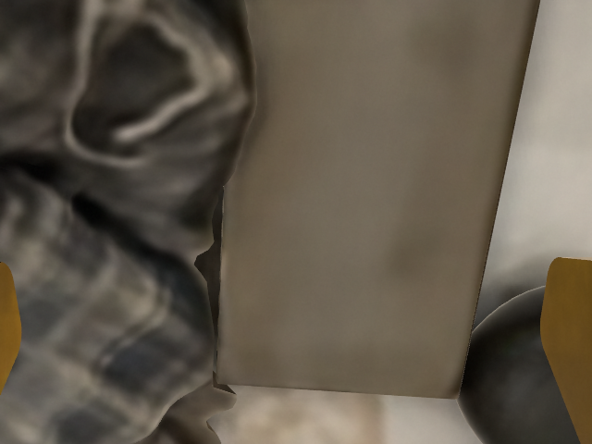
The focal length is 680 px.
> how far away is pixel [370, 358] from the camera in this shot
(Unit: m)
Roughly 0.170 m.
> how far away is pixel [576, 358] from the camera in this shot
(Unit: m)
Roughly 0.096 m.
> how far away is pixel [411, 283] from the camera in this shot
(Unit: m)
Roughly 0.164 m.
> how far away is pixel [552, 80] from the camera in this shot
(Unit: m)
Roughly 0.171 m.
> how far away is pixel [17, 19] from the camera in this shot
(Unit: m)
Roughly 0.127 m.
> how far away is pixel [472, 138] from the camera in this shot
(Unit: m)
Roughly 0.152 m.
> Quick one: depth of pixel [257, 316]? (Unit: m)
Roughly 0.167 m.
> distance from pixel [576, 358] to pixel [17, 19]? (Unit: m)
Roughly 0.113 m.
